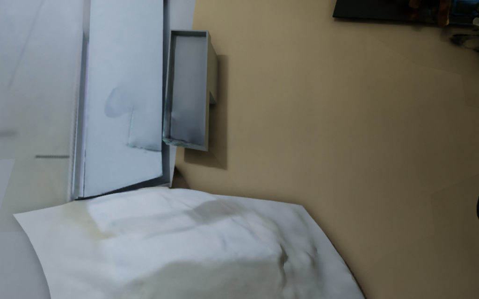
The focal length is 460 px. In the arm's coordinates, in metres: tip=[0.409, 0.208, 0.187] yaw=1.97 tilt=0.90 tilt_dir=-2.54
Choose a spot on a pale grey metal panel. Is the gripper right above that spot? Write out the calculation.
Pale grey metal panel: at (112, 96)
Spot straight below the gripper: below the image
Error right in the image: about -0.173 m
Error up in the image: about 0.200 m
Image right, in the arm's axes = (cos(yaw), sin(yaw)) = (cos(1.97), sin(1.97)) = (-0.389, 0.921)
Image up, in the arm's axes = (-sin(yaw), cos(yaw)) = (-0.921, -0.389)
Move = error right * image right + error up * image up = -0.173 * (-0.389, 0.921) + 0.200 * (-0.921, -0.389) = (-0.117, -0.237) m
New position = tip + move = (0.409, 0.208) + (-0.117, -0.237) = (0.292, -0.029) m
Distance to move = sqrt((-0.117)^2 + (-0.237)^2) = 0.264 m
Lined up (within 0.02 m)? 0.264 >= 0.02, so no
